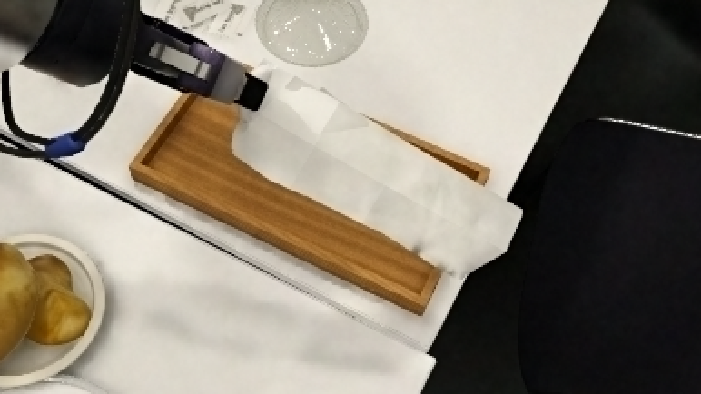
What's the camera depth reading for the golden bread roll located at (4, 289)? (in mm)
720
What's the camera depth reading for the wooden tray located at (360, 278)? (in mm)
793
What's the camera depth reading for the white paper napkin located at (424, 197)? (in mm)
637
What's the camera depth reading for the point at (358, 325)? (in mm)
792
